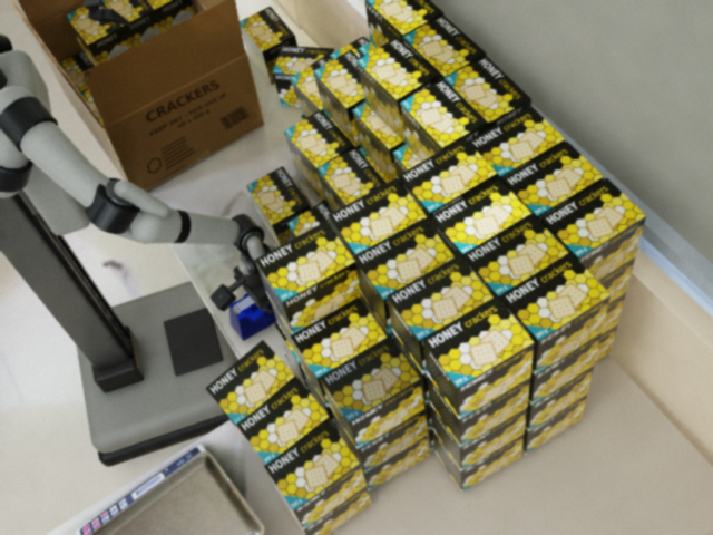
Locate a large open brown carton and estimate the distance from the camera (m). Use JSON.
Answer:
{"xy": [182, 94], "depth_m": 2.157}

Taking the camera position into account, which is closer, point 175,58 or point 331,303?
point 331,303

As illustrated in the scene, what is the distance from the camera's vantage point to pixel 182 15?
2.370 m

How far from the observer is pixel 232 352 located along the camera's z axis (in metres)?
2.738

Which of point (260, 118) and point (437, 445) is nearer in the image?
point (437, 445)

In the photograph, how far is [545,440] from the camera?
1.824 metres

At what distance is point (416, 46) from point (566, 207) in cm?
48.5

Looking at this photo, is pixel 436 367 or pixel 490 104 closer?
pixel 436 367

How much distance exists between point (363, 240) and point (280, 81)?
92.8 cm

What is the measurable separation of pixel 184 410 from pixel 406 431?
3.754 ft

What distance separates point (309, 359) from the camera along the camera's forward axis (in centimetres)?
157.5

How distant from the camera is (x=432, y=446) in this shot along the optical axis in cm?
183.4

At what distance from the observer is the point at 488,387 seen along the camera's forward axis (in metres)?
1.444

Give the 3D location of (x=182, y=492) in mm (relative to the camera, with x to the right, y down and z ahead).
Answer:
(-339, 436, 1755)

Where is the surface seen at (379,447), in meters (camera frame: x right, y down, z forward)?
(0.042, 0.330, 1.655)

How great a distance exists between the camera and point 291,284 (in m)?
1.517

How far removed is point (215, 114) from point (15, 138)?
2.316ft

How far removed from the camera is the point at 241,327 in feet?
6.539
